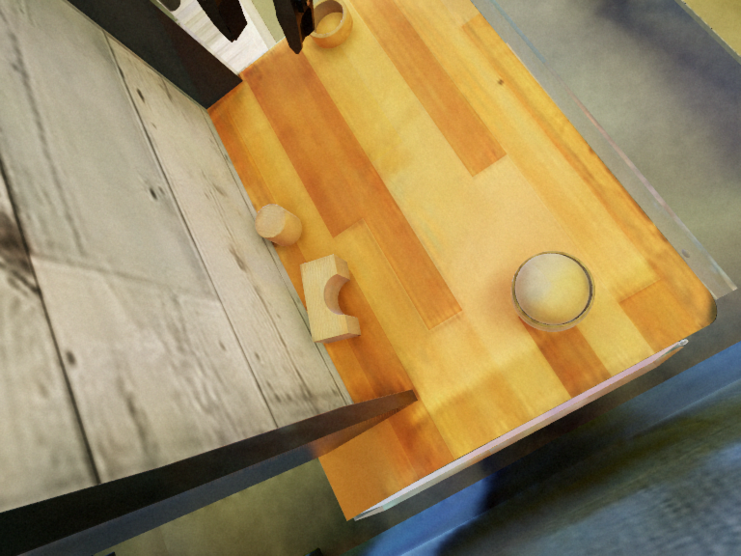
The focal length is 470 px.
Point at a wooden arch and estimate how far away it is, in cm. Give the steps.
Pixel: (324, 319)
Endpoints: (321, 257), (337, 340)
Size in the image = √((337 − 321)² + (340 − 257)²) = 85 px
Physical size ≈ 6.4 cm
Distance from the camera = focal length × physical size ÷ size in the image = 470 × 6.4 ÷ 85 = 35.4 cm
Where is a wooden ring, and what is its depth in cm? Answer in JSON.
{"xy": [336, 6], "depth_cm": 41.6}
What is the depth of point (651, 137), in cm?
82.6
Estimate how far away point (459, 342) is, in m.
0.341
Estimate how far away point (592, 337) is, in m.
0.314
